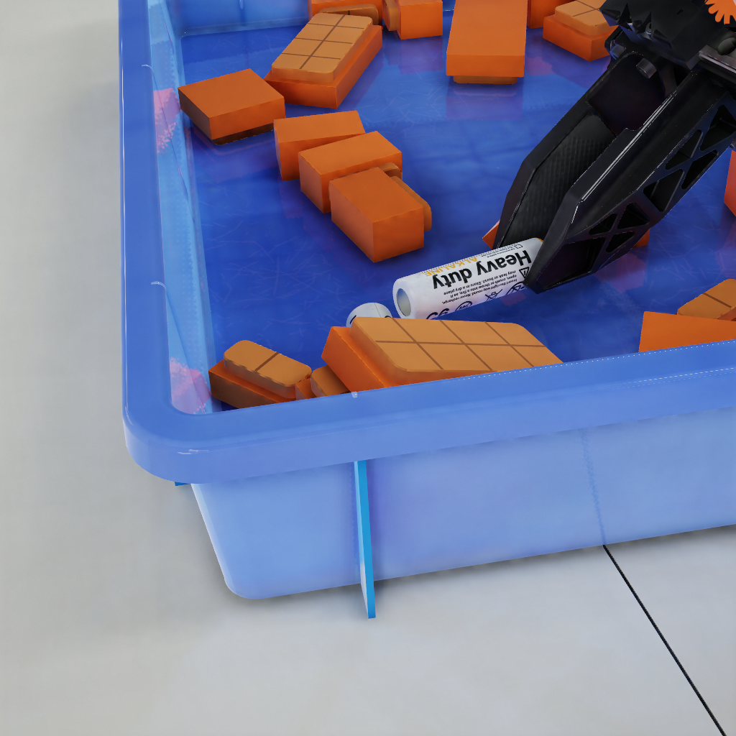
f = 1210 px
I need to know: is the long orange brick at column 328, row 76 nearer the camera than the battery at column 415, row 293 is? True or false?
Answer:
false
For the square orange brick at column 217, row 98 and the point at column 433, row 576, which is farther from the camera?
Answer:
the square orange brick at column 217, row 98
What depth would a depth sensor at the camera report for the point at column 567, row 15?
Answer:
522 millimeters
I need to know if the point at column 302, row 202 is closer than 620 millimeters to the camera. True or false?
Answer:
true
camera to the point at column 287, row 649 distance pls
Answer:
283 millimeters
